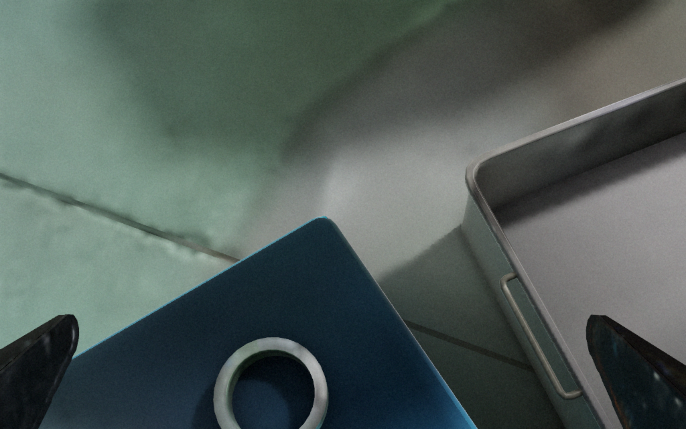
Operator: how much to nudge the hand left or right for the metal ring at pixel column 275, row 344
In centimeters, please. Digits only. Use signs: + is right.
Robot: -3.0
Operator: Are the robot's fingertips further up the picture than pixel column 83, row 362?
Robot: Yes
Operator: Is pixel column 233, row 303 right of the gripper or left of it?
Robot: left
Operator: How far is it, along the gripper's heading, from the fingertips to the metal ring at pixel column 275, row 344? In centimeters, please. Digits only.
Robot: 12.5
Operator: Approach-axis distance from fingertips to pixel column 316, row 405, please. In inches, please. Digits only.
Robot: 4.1
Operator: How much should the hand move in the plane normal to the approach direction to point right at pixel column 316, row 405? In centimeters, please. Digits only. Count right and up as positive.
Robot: -1.0, -12.4
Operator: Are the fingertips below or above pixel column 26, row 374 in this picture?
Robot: Above
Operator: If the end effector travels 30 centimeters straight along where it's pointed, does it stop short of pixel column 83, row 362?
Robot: No
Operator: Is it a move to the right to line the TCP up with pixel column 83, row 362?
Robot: No
